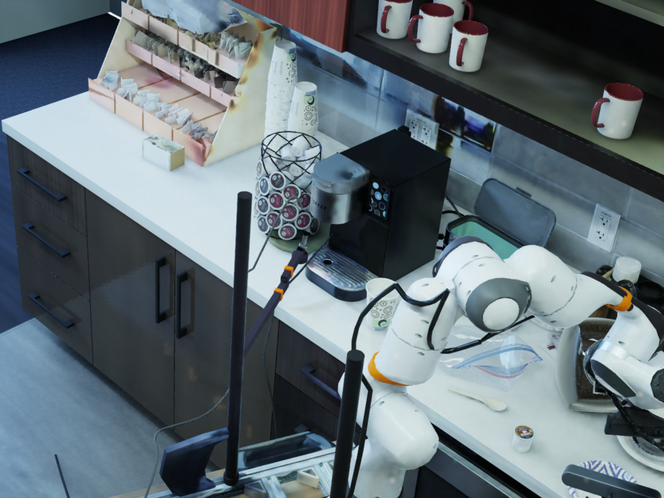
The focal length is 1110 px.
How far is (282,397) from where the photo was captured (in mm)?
3007

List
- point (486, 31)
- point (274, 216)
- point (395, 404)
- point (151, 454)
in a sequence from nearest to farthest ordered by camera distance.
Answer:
1. point (395, 404)
2. point (486, 31)
3. point (274, 216)
4. point (151, 454)

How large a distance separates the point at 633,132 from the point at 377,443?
0.898 metres

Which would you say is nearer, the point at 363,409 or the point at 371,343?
the point at 363,409

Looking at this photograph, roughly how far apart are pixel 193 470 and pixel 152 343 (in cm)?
109.0

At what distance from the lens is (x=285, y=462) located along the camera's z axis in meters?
2.486

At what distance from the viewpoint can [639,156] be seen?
2.313m

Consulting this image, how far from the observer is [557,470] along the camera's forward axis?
2.456m

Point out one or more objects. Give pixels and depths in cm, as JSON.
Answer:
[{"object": "coffee machine", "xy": [388, 180], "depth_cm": 278.1}, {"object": "cabinet door", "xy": [147, 292], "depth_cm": 330.1}, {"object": "coffee pod", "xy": [523, 436], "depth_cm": 247.1}, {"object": "drawer", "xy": [66, 200], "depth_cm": 343.4}, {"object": "mug", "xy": [620, 118], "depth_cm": 233.4}]

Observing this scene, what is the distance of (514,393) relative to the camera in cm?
265.3

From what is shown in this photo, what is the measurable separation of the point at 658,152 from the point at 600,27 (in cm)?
41.2

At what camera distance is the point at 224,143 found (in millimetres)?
3411

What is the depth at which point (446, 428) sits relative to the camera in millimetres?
2575

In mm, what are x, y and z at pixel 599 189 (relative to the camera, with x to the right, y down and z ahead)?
(670, -149, 2780)

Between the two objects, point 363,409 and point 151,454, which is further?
point 151,454

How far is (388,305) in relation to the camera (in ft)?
9.013

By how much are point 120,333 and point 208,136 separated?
0.686 m

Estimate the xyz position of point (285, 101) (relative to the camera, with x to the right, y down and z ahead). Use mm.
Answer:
(-136, -425, 3202)
